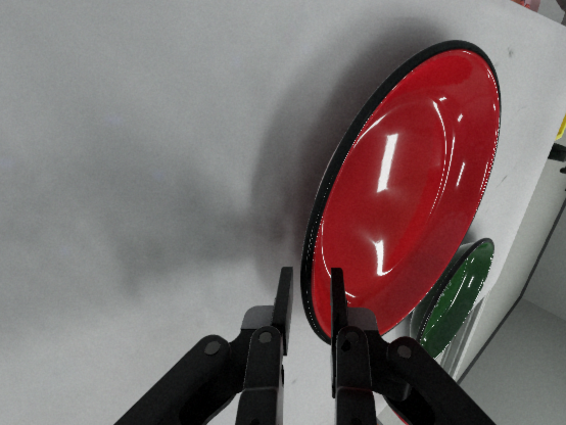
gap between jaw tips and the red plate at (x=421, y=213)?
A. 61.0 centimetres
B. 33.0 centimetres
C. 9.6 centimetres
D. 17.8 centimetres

D. 17.8 centimetres

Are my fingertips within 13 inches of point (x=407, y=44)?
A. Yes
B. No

A. Yes

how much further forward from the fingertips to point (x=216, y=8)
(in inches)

0.6 inches.

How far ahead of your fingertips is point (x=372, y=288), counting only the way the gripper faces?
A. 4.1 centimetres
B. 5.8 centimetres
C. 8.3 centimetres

C. 8.3 centimetres

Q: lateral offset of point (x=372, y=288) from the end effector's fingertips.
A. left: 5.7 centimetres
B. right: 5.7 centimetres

B. right: 5.7 centimetres

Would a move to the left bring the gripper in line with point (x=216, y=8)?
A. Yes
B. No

A. Yes

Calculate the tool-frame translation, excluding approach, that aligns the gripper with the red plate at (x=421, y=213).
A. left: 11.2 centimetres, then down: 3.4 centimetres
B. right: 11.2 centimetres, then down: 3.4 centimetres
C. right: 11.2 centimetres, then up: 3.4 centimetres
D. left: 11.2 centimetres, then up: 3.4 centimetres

B. right: 11.2 centimetres, then down: 3.4 centimetres

